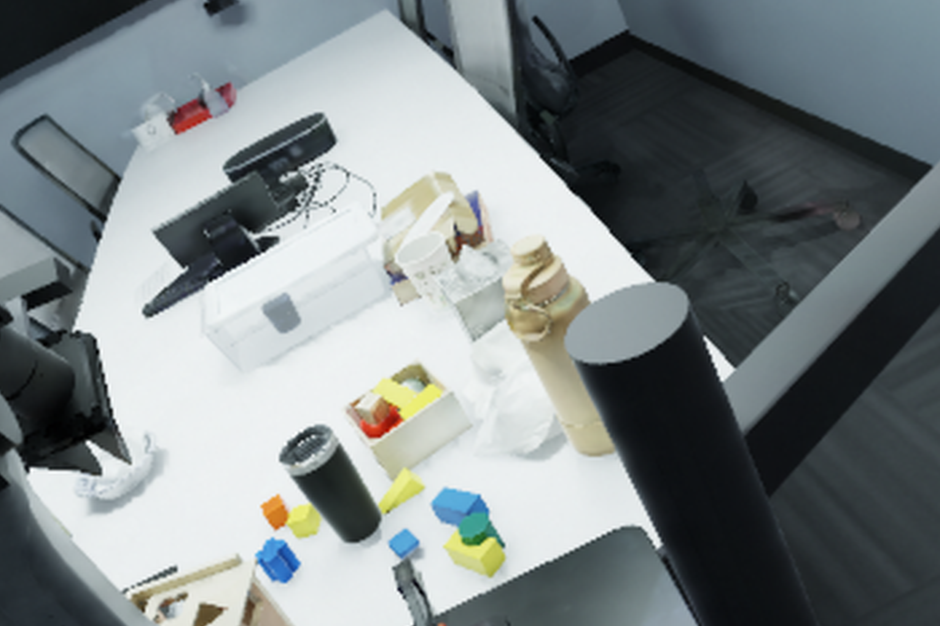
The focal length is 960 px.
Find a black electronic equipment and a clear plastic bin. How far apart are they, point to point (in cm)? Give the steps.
Black electronic equipment: at (213, 224), depth ~ 209.0 cm
Clear plastic bin: at (310, 315), depth ~ 169.2 cm
Gap in the image plane ~ 34.2 cm
Depth gap = 209.0 - 169.2 = 39.8 cm
Total distance = sqrt(gap in the image plane**2 + depth gap**2) = sqrt(34.2**2 + 39.8**2) = 52.5 cm
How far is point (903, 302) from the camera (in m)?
0.29
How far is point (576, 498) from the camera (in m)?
1.06
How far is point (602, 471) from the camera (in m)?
1.08
